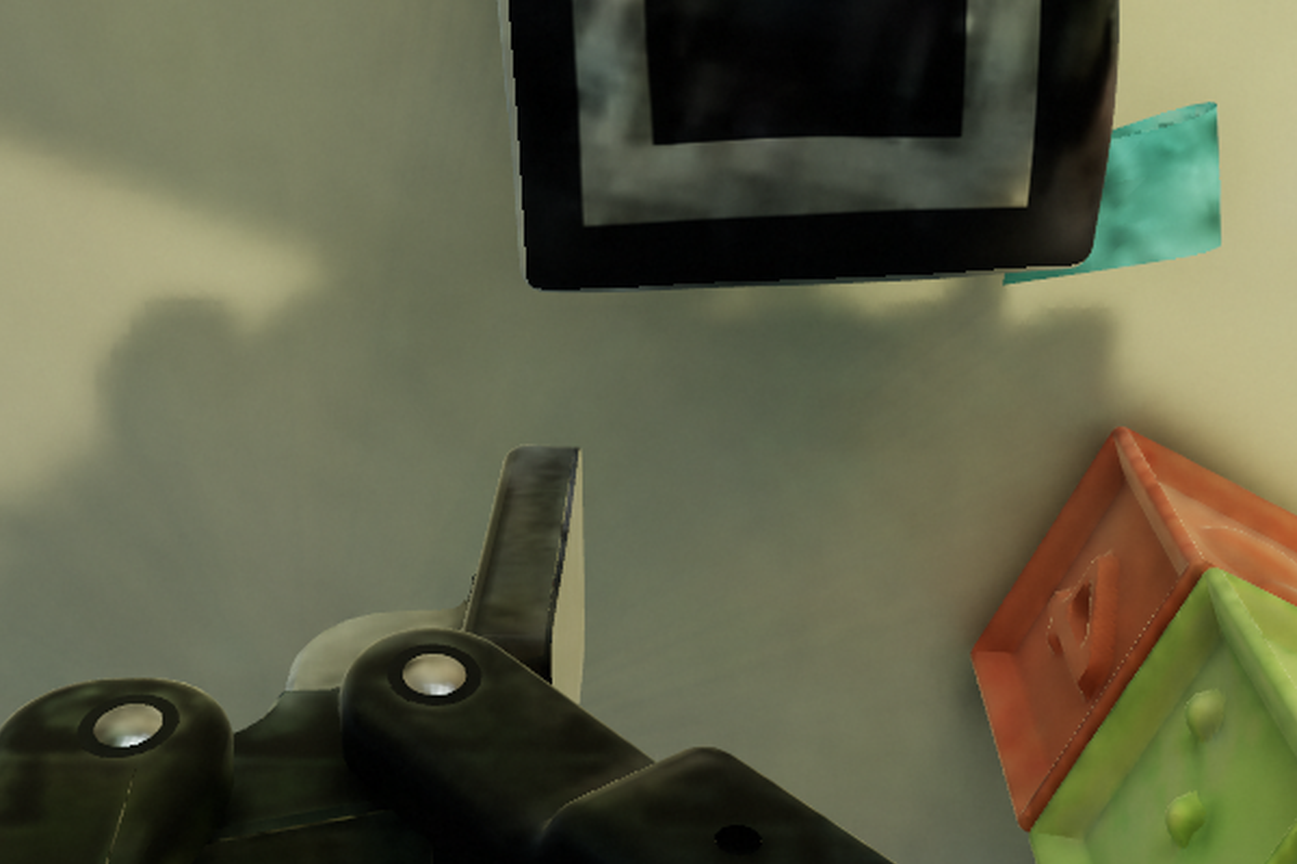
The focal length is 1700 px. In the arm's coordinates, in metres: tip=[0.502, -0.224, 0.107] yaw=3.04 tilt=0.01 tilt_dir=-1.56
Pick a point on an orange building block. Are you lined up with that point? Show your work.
Orange building block: at (1040, 637)
Spot straight below the gripper: (876, 165)
Gap right in the image ≈ 0.032 m
Gap up in the image ≈ -0.084 m
Image right, in the arm's axes = (cos(yaw), sin(yaw)) = (cos(3.04), sin(3.04)) = (-0.995, 0.101)
Image up, in the arm's axes = (-sin(yaw), cos(yaw)) = (-0.101, -0.995)
Move = gap right × image right + gap up × image up = 0.032 × (-0.995, 0.101) + (-0.084) × (-0.101, -0.995) = (-0.023, 0.087) m
Target = tip + move = (0.502, -0.224) + (-0.023, 0.087) = (0.479, -0.137) m
Distance to move = √((-0.023)² + 0.087²) = 0.090 m
Lined up (within 0.02 m)? 0.090 ≥ 0.02, so no
